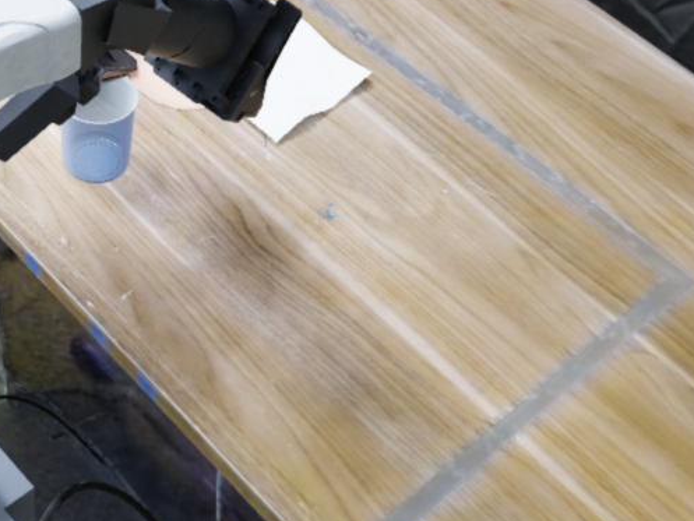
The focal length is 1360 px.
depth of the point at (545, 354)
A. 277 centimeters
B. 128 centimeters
B. 128 centimeters
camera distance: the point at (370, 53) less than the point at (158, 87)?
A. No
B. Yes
A. No
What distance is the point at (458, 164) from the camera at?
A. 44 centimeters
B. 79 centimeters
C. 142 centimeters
C. 142 centimeters
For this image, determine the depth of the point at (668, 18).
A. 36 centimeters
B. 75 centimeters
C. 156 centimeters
C. 156 centimeters
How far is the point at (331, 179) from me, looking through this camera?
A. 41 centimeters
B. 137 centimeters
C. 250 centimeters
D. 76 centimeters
B. 137 centimeters
